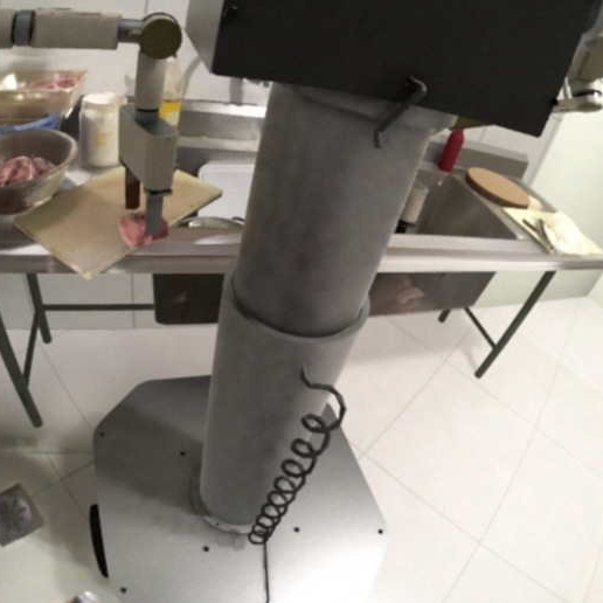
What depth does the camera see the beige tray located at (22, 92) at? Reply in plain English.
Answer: Roughly 26.7 in from the viewpoint.
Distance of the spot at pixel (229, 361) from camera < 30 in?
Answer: Yes.
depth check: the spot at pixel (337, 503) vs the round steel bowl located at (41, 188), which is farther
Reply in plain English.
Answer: Looks like the spot at pixel (337, 503).
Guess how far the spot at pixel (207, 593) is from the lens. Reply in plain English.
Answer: It's about 25.3 in away.
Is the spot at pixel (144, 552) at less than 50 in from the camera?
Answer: Yes.
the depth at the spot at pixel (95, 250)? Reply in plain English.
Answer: Roughly 24.2 in.
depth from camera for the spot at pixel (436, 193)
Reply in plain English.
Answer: The camera is 53.9 in from the spot at pixel (436, 193).
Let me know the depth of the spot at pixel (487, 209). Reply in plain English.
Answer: I'd say 46.5 in.
